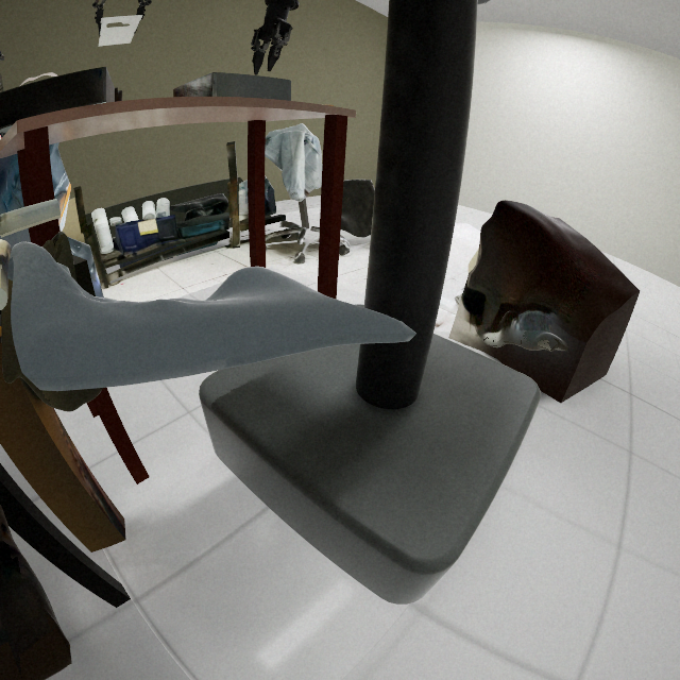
How much distance lies between the cloth-draped chair at (298,170) and the white bottle at (100,222), point to point in millimetres? Use a full sentence.

Between the cloth-draped chair at (298,170) and the white bottle at (100,222), the distance is 1143 mm.

I want to know how far the blue crate at (151,228) is from the camera. (in millimetres) Use a full sentence.

The camera sees the blue crate at (151,228) at a depth of 1747 mm.

what depth is the white bottle at (100,222) at
(in millimetres) Use a full sentence.

The white bottle at (100,222) is at a depth of 1520 mm.

Answer this for the image: the spot at (107,320) closer to the camera than the cloth-draped chair at (298,170)? Reply YES or NO.

YES

Estimate the true distance between the blue crate at (151,228) and the spot at (217,396). (in millimetres) Use a full sentence.

The blue crate at (151,228) and the spot at (217,396) are 1606 mm apart.

What's the depth to the spot at (319,411) in millimetres? Use a full sentence.

Looking through the camera, the spot at (319,411) is about 621 mm away.

